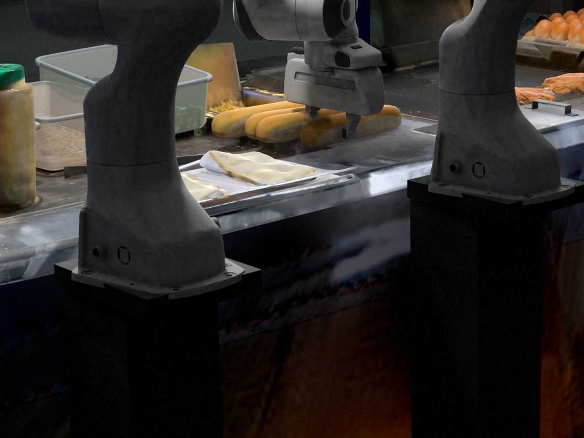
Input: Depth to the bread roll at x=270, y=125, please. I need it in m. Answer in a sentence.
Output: The camera is 2.66 m from the bread roll at x=270, y=125.
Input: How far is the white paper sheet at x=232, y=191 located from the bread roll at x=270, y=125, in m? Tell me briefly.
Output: Somewhere around 0.31 m.
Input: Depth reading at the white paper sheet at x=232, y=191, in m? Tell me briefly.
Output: Somewhere near 2.38 m.
